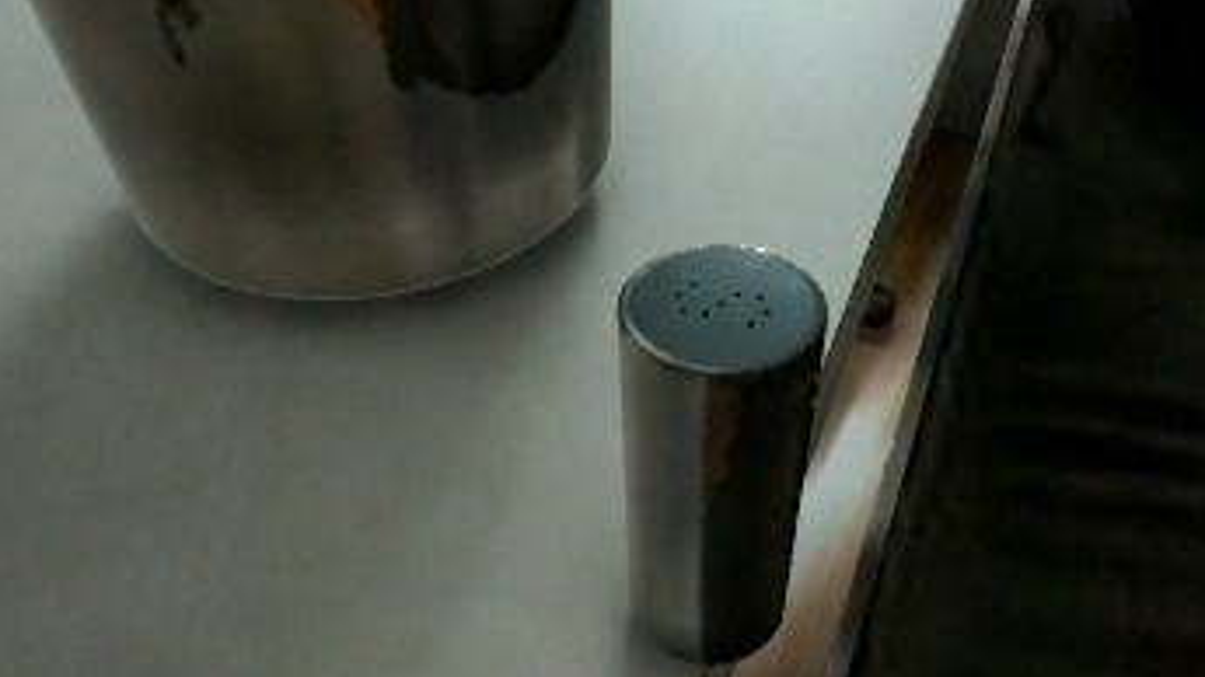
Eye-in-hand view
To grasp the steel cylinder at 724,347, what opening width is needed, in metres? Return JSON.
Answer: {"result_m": 0.031}
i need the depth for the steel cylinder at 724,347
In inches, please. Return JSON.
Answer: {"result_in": 5.9}
